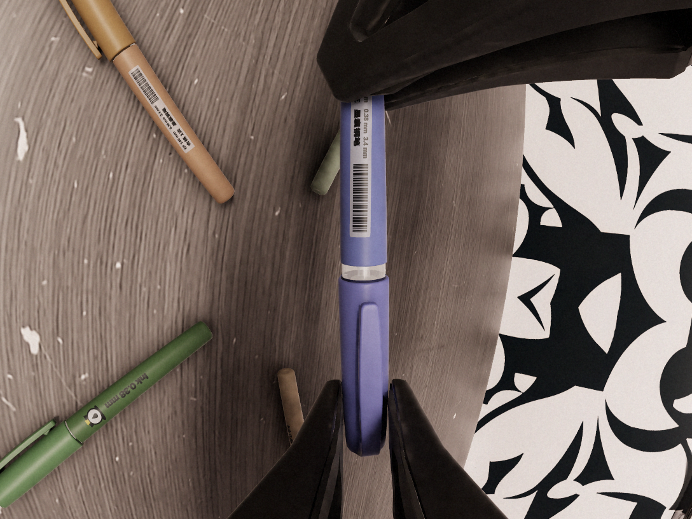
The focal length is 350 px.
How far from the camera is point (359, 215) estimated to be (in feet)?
0.263

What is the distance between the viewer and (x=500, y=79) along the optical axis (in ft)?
0.208

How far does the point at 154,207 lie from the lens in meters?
0.130

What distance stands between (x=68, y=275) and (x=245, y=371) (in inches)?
3.98

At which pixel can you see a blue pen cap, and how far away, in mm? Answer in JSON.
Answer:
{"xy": [355, 303], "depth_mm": 83}

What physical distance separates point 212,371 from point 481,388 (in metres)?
0.415

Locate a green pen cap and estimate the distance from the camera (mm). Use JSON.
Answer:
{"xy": [46, 461], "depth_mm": 86}

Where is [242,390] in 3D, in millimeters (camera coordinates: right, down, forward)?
(-56, 70, 171)

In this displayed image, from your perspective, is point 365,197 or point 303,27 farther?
point 303,27

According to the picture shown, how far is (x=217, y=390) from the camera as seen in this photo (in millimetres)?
160

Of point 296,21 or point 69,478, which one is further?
point 296,21

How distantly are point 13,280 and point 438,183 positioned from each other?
295mm

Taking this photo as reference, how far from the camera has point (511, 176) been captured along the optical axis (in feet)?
1.414

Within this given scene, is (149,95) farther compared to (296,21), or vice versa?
(296,21)

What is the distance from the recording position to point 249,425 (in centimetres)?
17.6

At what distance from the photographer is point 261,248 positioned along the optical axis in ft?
0.563

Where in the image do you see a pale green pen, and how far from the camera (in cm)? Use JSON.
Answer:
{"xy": [318, 187], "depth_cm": 18.3}

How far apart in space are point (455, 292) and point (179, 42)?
1.019 feet

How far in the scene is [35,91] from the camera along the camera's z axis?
8.3 cm

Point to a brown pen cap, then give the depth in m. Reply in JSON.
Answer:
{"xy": [95, 4], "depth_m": 0.081}

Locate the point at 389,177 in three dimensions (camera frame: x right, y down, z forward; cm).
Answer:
(3.0, -5.7, 23.8)
